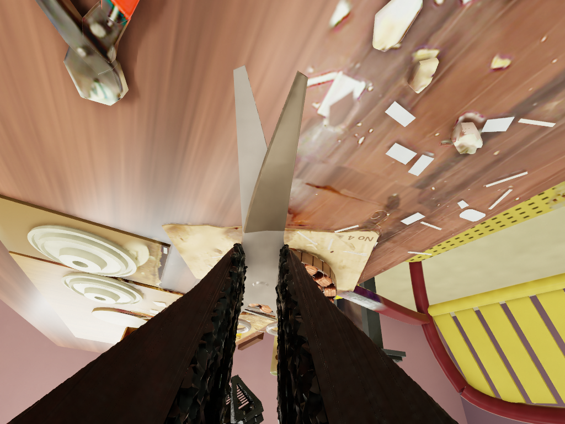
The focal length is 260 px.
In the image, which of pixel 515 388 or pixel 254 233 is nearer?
pixel 254 233

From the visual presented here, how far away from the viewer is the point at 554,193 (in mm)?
590

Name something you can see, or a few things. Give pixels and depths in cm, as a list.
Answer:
- white offcut (427, 160): 20.1 cm
- silver steel scissors (264, 212): 7.7 cm
- red handled pliers (92, 42): 14.4 cm
- armchair (516, 303): 67.6 cm

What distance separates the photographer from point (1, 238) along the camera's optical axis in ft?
1.22

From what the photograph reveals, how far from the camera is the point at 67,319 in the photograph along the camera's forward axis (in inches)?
28.85

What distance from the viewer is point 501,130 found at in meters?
0.18

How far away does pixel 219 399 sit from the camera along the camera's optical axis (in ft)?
0.23

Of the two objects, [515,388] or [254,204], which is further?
[515,388]

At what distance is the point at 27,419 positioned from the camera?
3.1 centimetres

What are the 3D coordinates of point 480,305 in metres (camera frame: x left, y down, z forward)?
(-0.546, 0.258, 0.730)

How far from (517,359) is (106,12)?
97.1 cm

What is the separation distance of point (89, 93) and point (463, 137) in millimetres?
244

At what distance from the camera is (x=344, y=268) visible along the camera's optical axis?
349 mm

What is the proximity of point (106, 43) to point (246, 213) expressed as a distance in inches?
5.57

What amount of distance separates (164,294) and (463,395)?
2.669ft

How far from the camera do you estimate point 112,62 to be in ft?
0.51

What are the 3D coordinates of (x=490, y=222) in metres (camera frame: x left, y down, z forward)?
(-0.541, 0.028, 0.687)

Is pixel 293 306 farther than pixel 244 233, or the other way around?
pixel 244 233
